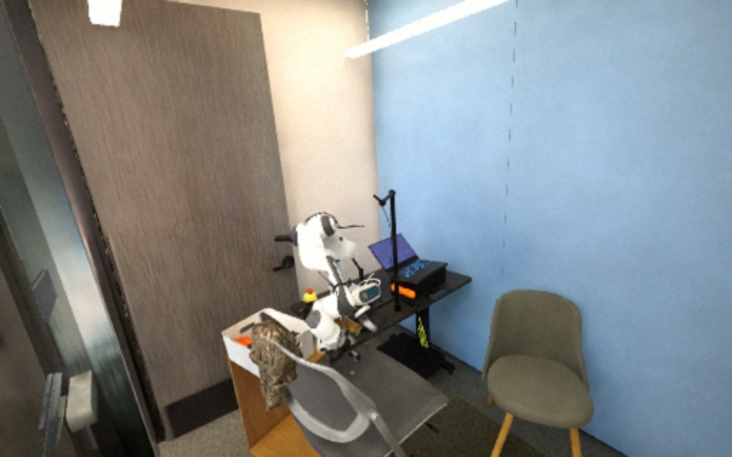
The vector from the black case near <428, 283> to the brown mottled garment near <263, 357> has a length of 1.24 meters.
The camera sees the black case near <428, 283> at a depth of 2.01 meters.
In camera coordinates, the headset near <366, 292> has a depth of 1.68 meters.
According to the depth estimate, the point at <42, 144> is 0.74 meters from the camera.
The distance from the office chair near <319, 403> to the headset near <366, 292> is 0.73 meters.
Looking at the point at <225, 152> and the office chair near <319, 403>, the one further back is the point at <225, 152>.
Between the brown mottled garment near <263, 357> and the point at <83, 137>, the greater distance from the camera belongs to the point at <83, 137>.
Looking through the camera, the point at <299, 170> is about 2.32 meters away.
